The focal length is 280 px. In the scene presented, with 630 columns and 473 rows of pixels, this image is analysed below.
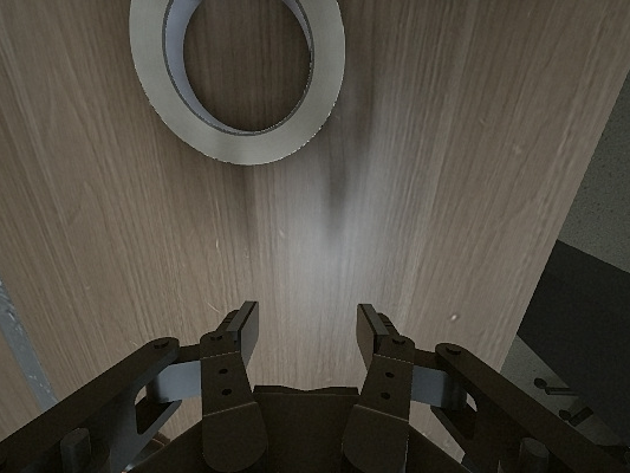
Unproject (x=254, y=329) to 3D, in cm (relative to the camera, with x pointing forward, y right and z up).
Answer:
(14.1, -3.1, -4.8)

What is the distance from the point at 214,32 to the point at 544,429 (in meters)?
0.228

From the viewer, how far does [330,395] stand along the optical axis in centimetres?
7.8

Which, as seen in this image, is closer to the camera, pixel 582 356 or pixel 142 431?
pixel 142 431

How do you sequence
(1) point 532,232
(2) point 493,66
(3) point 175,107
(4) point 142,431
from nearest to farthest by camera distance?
(4) point 142,431, (3) point 175,107, (2) point 493,66, (1) point 532,232

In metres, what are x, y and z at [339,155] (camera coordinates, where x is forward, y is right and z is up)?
(0.196, 0.017, 0.057)

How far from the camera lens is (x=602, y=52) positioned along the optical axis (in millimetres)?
178

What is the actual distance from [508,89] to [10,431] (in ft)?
1.859

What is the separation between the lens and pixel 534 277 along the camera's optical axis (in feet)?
0.794

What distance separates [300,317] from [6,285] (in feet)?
0.818

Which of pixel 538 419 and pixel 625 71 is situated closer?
pixel 538 419

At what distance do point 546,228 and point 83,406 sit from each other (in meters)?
0.294

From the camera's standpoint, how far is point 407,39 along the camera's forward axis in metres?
0.171

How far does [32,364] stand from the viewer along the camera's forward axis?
0.851 ft

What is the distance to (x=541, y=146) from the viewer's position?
199mm

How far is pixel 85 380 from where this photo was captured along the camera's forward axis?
0.270 meters

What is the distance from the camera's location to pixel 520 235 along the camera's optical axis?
8.90 inches
